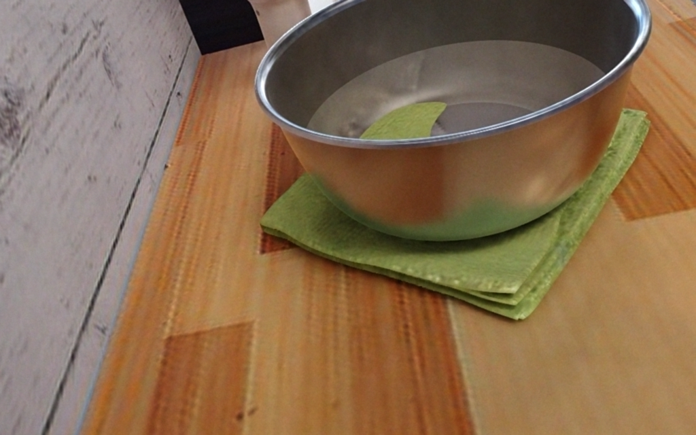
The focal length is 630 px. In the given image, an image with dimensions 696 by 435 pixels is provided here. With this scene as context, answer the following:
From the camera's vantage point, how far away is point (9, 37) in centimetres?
18.9

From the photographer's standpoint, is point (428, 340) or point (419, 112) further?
point (419, 112)

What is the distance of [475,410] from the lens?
0.159 metres

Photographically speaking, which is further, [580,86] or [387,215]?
[580,86]

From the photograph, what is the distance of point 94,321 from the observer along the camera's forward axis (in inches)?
7.99

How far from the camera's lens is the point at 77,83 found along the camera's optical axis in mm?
223

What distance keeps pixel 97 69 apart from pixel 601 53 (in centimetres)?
18.4

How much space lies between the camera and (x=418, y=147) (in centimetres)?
15.4

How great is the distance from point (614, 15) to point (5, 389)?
0.206 metres

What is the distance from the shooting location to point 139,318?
21.4cm

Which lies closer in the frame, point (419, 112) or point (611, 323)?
point (611, 323)

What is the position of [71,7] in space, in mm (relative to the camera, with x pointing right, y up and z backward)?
(-102, 77, -230)

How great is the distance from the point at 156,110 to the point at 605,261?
205mm

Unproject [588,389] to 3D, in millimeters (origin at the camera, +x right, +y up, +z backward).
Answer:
(60, -42, -156)

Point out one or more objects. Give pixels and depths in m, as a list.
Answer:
- silver bowl [462, 182]: 0.165 m

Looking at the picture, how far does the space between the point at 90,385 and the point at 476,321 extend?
0.390 ft

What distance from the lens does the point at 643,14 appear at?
0.177 metres

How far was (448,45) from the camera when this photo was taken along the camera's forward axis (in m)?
0.256
